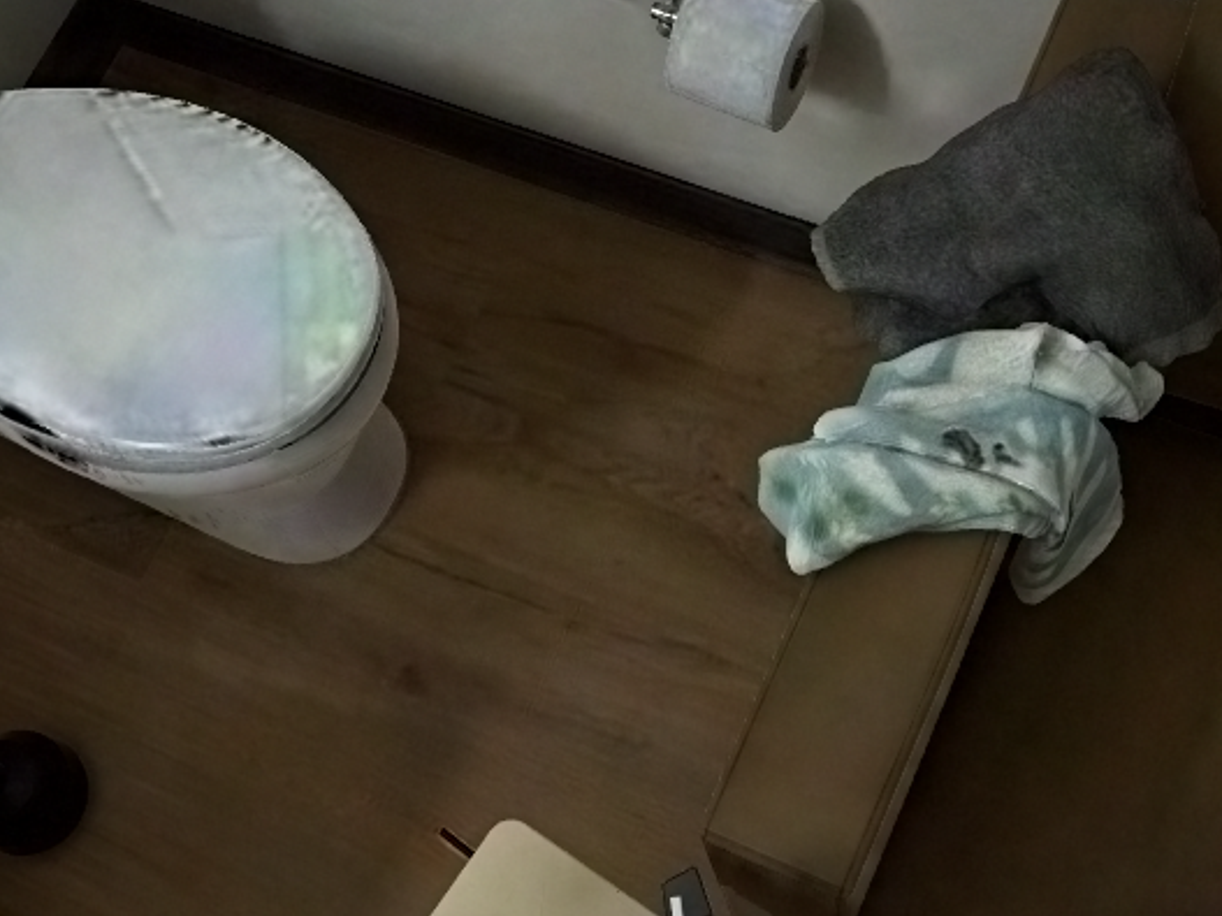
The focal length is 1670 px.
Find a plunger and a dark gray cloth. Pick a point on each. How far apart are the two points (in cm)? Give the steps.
Plunger: pixel (15, 775), depth ≈ 181.3 cm
Dark gray cloth: pixel (1051, 170), depth ≈ 108.2 cm
Difference in the image plane ≈ 102.0 cm
Depth difference = 181.3 − 108.2 = 73.1 cm
Distance = √(difference in the image plane² + depth difference²) = √(102.0² + 73.1²) = 125.5 cm
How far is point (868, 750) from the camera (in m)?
1.07
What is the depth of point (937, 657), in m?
1.08
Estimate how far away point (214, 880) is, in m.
1.85
